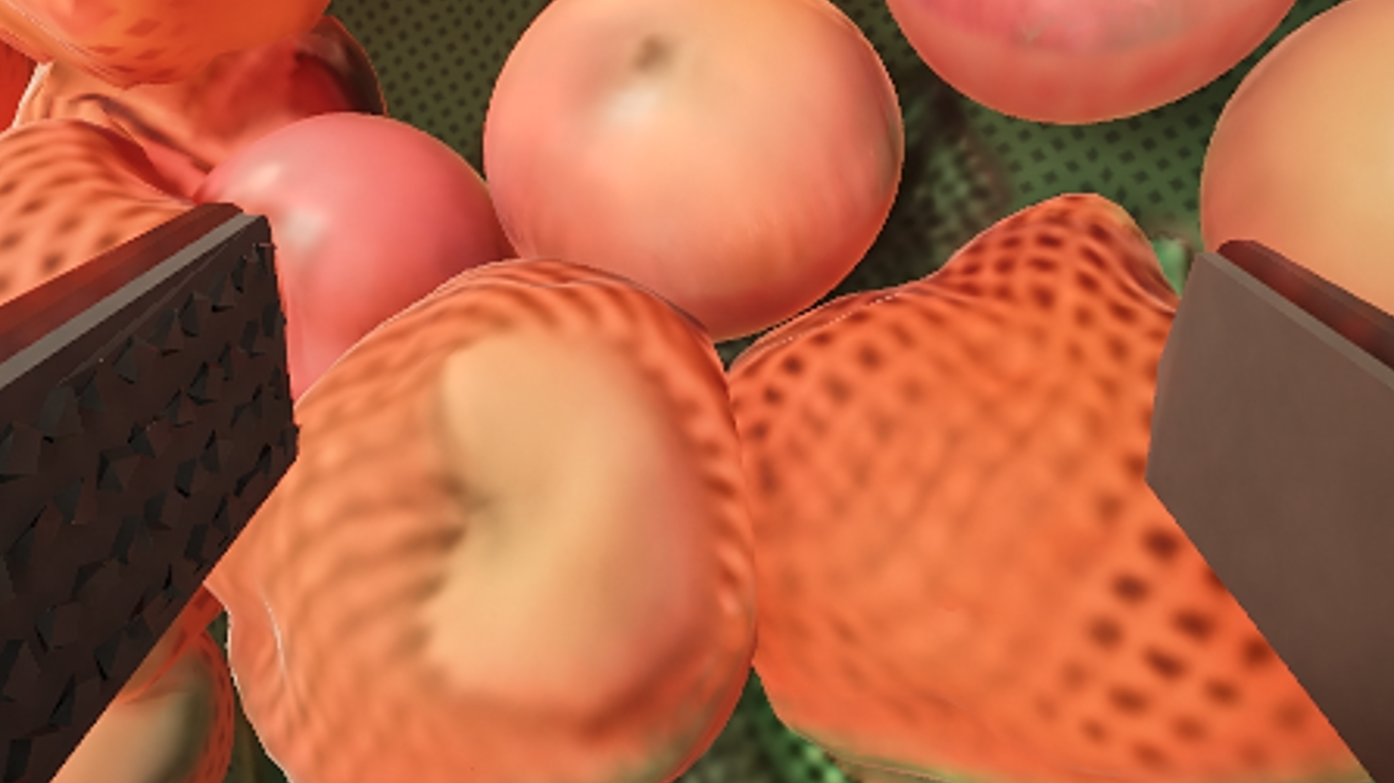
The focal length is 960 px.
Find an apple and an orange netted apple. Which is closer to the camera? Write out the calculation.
Apple: pixel (787, 116), depth ≈ 17.2 cm
Orange netted apple: pixel (385, 622), depth ≈ 13.6 cm
Compare the depths: 13.6 < 17.2
Answer: orange netted apple
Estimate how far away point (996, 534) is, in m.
0.144
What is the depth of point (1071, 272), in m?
0.168
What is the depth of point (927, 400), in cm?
15.5
